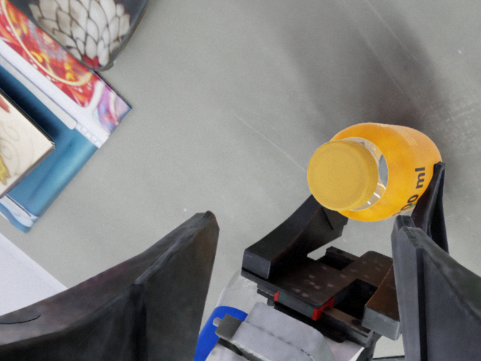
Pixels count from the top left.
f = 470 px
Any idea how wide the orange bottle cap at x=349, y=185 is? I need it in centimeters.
4.0 centimeters
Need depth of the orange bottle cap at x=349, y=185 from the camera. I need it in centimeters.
25.4 centimeters
